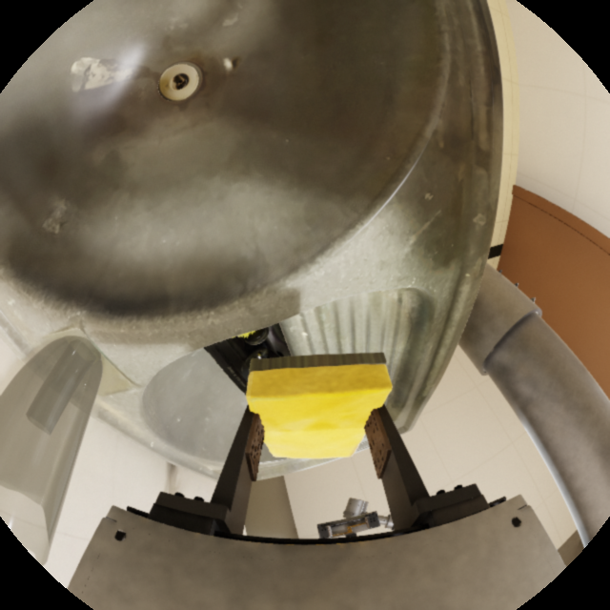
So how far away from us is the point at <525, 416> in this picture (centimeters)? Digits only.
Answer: 24.5
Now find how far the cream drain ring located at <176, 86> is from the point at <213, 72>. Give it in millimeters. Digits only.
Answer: 65
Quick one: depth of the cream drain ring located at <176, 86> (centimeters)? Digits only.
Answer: 23.8
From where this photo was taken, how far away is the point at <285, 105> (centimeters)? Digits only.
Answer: 25.1
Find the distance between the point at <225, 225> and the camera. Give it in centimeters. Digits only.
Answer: 28.5
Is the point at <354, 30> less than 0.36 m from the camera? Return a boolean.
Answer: true
